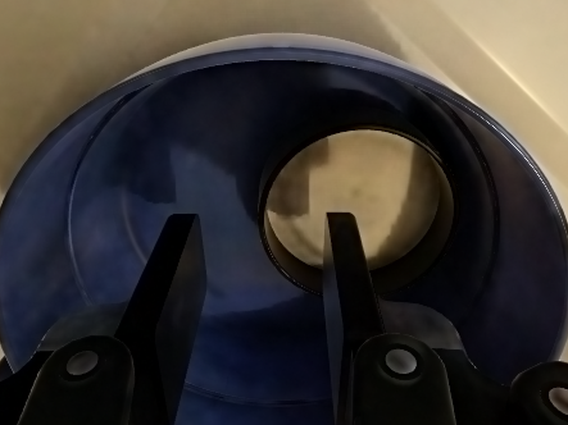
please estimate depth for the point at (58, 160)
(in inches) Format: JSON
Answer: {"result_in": 3.5}
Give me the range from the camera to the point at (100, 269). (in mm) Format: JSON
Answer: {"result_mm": 127}
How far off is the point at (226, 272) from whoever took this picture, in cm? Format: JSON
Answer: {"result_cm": 14.4}
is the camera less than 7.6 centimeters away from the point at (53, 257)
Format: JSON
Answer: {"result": false}
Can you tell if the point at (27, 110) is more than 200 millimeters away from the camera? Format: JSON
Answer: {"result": false}
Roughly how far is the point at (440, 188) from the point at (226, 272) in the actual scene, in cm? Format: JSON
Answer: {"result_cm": 6.6}
